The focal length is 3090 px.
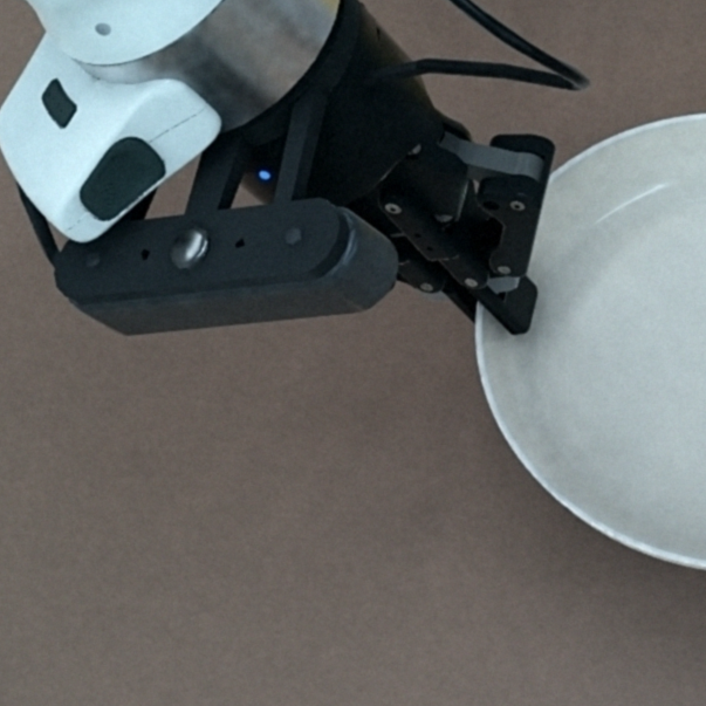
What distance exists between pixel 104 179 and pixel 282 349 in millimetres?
250

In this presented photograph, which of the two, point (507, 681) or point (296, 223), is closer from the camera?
point (296, 223)

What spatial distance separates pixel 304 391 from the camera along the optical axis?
1.25m

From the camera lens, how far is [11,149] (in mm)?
1049

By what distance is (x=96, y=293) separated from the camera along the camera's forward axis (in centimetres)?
103.9

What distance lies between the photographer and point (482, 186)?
1083 millimetres

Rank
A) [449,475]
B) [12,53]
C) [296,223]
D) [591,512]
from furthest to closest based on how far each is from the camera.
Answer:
[12,53] > [449,475] > [591,512] > [296,223]

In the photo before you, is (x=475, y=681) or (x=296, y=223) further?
(x=475, y=681)

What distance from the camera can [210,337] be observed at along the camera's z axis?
1.26 metres

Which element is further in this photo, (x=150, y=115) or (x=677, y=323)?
(x=677, y=323)

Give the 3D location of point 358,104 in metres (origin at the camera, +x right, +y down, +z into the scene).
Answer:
(0.002, -0.084, 1.045)

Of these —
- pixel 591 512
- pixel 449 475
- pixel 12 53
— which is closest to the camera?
pixel 591 512

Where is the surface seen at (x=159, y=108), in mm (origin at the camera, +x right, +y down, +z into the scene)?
(-63, -80, 1006)

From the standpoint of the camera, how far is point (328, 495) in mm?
1221

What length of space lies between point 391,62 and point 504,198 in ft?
0.21

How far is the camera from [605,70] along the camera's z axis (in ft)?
4.31

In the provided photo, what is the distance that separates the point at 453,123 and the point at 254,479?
0.21m

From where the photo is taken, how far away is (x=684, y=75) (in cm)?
131.0

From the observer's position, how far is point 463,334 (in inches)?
49.37

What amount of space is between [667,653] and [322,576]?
137 millimetres

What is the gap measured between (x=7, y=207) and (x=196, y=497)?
163mm

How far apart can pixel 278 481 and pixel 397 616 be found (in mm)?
77

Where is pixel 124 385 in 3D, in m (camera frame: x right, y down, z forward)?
(-0.092, 0.013, 1.254)
